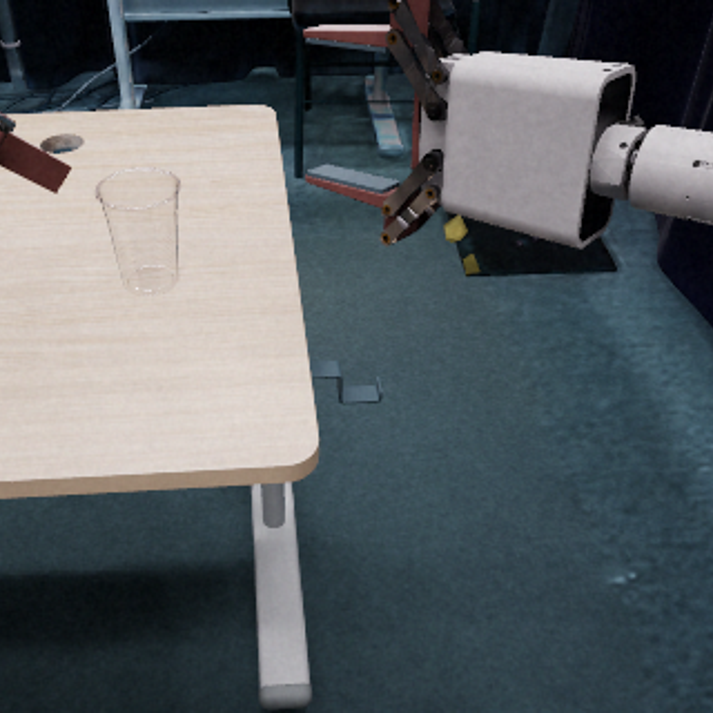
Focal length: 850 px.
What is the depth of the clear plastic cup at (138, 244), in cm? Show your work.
True size ≈ 10.9 cm
Endpoints: (138, 167), (138, 296)
Size in pixels = 296 - 167 = 129 px
Distance from the camera = focal length × true size / size in pixels = 850 × 10.9 / 129 = 71.8 cm
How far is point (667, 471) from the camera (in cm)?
146.0
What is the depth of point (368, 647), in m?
1.215
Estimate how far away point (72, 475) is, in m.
0.582
